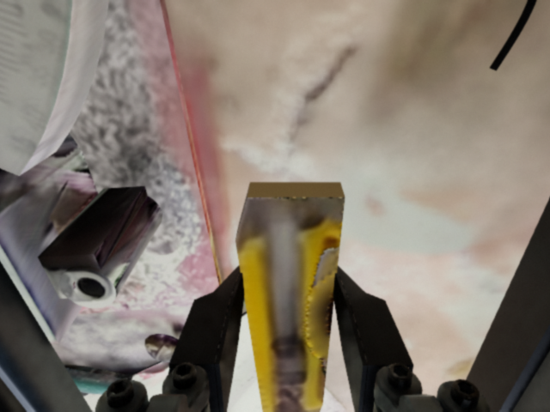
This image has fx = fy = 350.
<question>Could you estimate how far pixel <64, 2> is from the camera, in cm?</question>
<answer>13</answer>
<question>Pixel <329, 274> to the long yellow block at <285, 359>, how far, in cm?</question>
<answer>5</answer>
<question>How far away from the viewer does the long yellow block at <285, 359> sit, in cm?</question>
<answer>16</answer>
